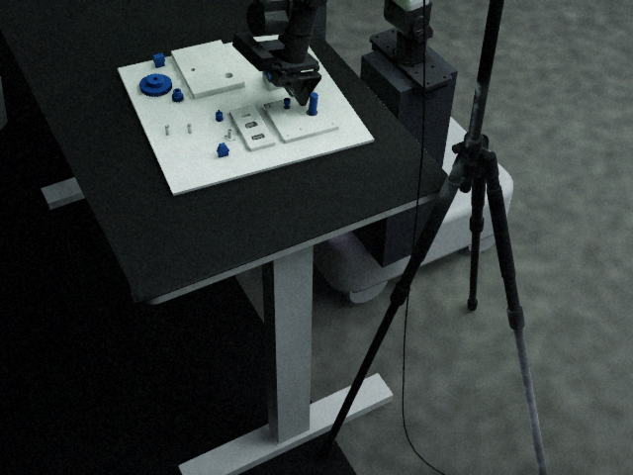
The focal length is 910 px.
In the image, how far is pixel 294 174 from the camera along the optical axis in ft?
5.286

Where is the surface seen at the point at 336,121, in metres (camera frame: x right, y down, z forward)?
(0.038, -0.218, 1.703)

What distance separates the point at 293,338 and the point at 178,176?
1.355 feet

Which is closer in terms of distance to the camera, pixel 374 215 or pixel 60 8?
pixel 374 215

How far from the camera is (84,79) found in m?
1.788

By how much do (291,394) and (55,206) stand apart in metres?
1.037

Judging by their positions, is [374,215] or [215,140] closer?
[374,215]

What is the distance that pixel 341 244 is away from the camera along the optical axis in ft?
7.242

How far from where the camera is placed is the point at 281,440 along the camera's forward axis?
80.39 inches

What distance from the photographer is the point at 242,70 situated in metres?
1.805

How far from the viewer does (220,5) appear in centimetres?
197.5

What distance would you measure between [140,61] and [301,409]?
81.3cm

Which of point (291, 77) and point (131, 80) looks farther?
point (131, 80)

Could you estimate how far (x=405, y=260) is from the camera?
230.8 centimetres

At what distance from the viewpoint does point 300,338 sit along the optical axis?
180.1cm

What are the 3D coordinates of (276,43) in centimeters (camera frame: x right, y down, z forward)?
(-7.0, -34.1, 159.2)

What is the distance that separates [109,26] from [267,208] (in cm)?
64.2
